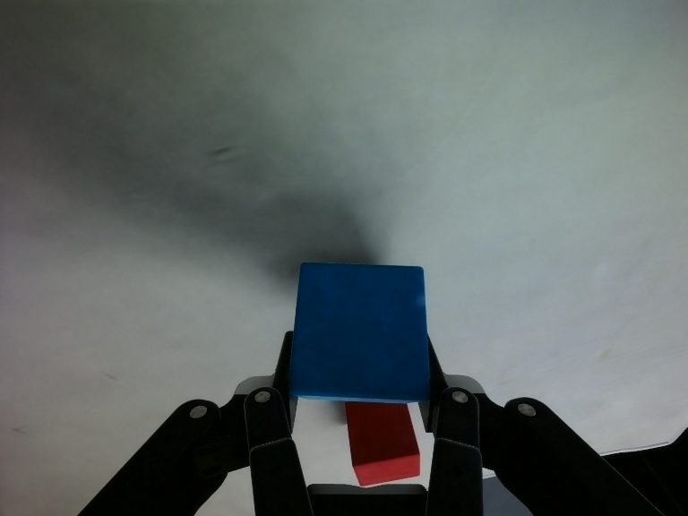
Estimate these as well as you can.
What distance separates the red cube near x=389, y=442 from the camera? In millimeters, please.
255
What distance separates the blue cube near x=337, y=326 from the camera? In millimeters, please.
128
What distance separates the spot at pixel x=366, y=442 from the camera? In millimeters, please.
258
